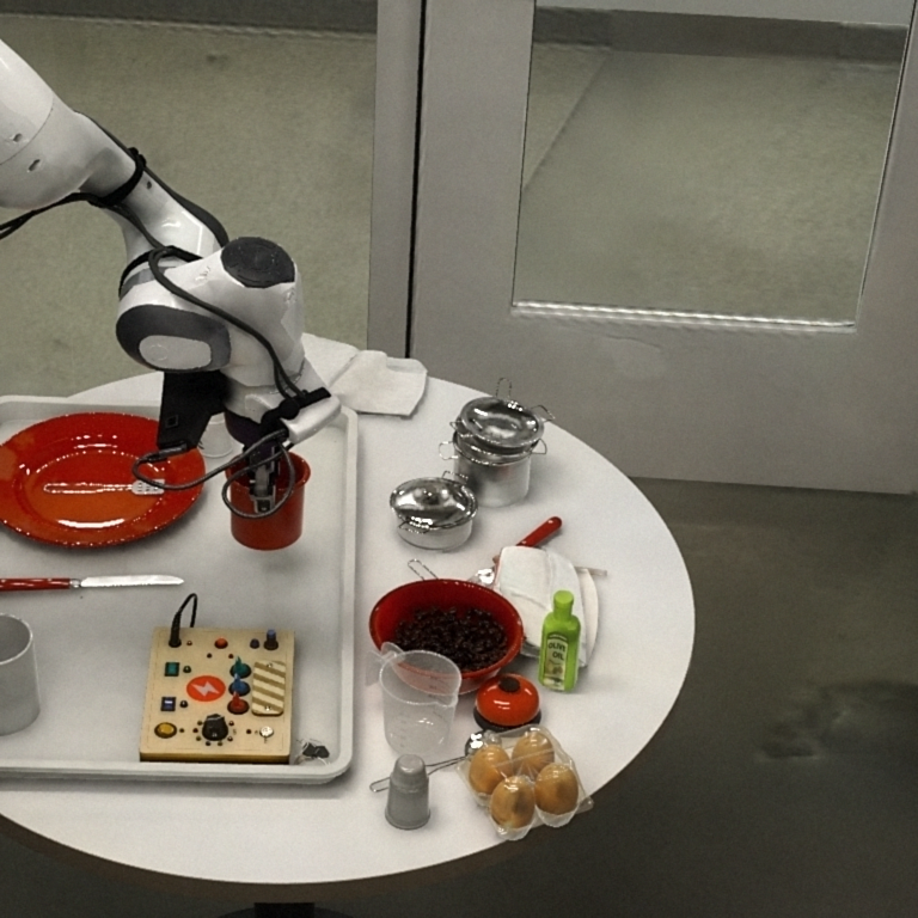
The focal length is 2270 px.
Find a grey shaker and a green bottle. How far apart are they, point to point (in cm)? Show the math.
Grey shaker: at (415, 813), depth ≈ 221.3 cm
Green bottle: at (563, 659), depth ≈ 237.0 cm
Offset in the image plane ≈ 20.4 cm
Depth offset = 237.0 - 221.3 = 15.7 cm
Distance = √(offset in the image plane² + depth offset²) = √(20.4² + 15.7²) = 25.7 cm
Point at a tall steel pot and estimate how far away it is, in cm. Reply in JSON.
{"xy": [497, 494], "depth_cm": 264.2}
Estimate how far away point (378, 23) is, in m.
3.461
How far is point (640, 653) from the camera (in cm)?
245.8
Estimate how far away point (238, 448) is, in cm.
271.6
